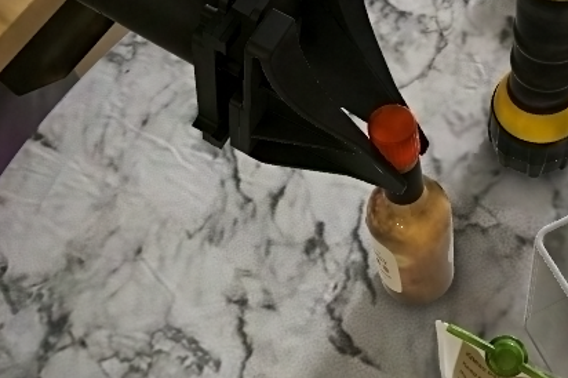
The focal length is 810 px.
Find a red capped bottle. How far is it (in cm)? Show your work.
Position in the image: (425, 215)
Endpoints: (372, 243), (452, 222)
Span in pixels = √((452 - 372)² + (243 - 222)²) = 83 px
Physical span ≈ 4.7 cm
Distance from the camera = focal length × physical span / span in pixels = 810 × 4.7 / 83 = 45.9 cm
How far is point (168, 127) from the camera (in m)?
0.605
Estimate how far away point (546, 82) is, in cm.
47.8
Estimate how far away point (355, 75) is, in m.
0.380
